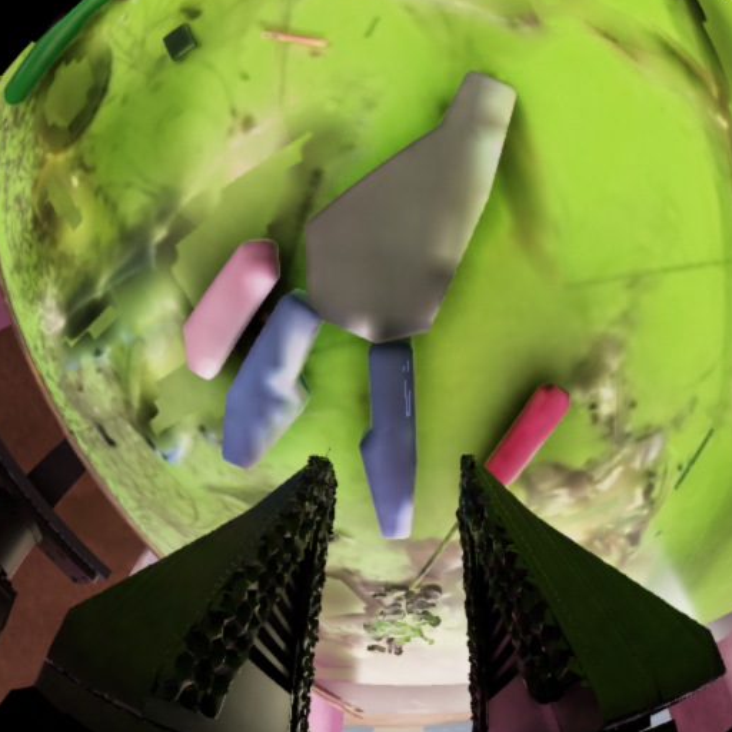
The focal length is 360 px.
the small red handled screwdriver near (531, 428) → the point at (728, 452) length: 0.156 m
the small red handled screwdriver near (531, 428) camera range: 0.120 m
depth of the point at (113, 142): 0.102 m
